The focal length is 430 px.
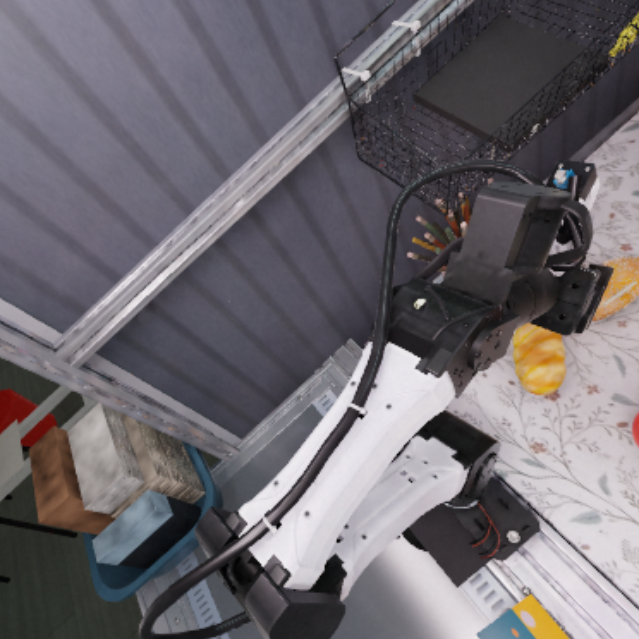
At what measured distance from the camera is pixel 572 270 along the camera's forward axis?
0.420m

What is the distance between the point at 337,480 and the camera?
0.286 metres

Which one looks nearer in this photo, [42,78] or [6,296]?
[42,78]

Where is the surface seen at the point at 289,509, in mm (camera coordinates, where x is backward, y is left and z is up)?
(-278, 20, -127)

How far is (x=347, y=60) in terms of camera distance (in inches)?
20.10

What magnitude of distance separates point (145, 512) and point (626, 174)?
90.0 centimetres

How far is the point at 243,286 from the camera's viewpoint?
1.952 ft

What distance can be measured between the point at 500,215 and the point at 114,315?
0.394 metres

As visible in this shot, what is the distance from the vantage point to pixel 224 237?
1.765 ft

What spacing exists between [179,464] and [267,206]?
0.463 m

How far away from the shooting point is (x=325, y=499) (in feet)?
0.926

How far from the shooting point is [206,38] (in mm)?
415

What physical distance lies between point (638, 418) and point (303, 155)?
1.561 ft

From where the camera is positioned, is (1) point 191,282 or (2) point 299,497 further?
(1) point 191,282

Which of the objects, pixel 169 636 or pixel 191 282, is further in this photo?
pixel 191 282

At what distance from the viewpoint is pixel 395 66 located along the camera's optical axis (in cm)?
51.4

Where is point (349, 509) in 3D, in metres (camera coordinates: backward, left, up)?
(-0.304, -0.021, -0.137)
